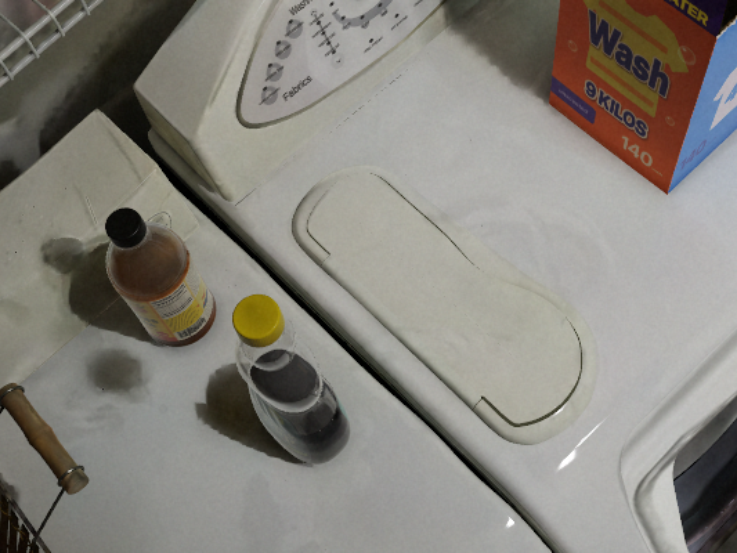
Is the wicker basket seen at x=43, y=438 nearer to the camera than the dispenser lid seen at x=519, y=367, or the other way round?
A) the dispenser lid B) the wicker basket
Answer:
B)
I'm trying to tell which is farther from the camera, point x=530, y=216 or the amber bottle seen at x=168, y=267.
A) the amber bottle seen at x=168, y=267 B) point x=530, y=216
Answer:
B)
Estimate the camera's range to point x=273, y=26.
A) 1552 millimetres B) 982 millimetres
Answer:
B)
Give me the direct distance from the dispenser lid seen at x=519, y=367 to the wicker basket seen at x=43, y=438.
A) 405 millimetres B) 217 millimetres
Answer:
A)
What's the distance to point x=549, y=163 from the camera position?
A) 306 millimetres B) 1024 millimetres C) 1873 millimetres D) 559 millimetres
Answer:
B)
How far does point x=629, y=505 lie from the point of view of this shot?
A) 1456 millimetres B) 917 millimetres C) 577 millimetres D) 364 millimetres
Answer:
B)
